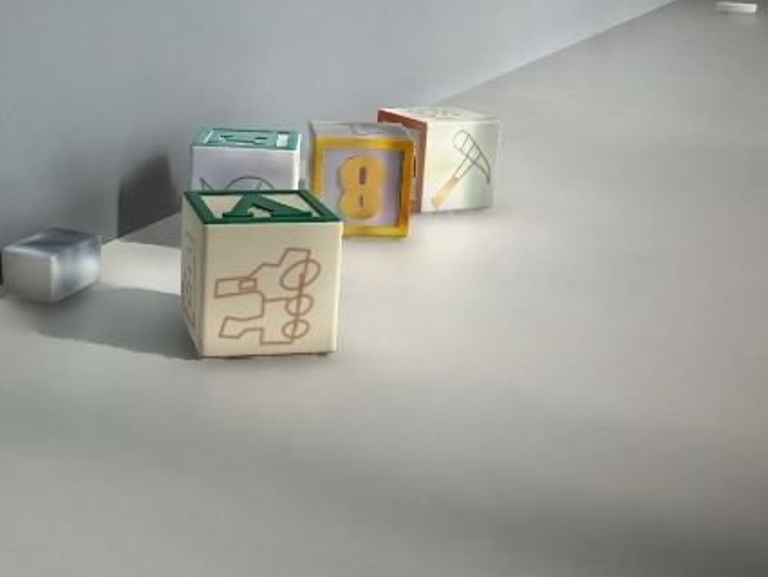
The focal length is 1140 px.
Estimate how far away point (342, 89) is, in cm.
48.7
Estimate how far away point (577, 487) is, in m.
0.191
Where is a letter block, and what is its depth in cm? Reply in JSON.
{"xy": [284, 237], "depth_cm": 23.6}
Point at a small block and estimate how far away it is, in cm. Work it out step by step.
Pixel: (53, 274)
Edges: (1, 264), (101, 264)
Span in pixels = 101 - 1 = 100 px
True span ≈ 2.6 cm
Distance from the camera = focal length * true span / span in pixels = 1140 * 2.6 / 100 = 29.6 cm
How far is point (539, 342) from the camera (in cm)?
25.9
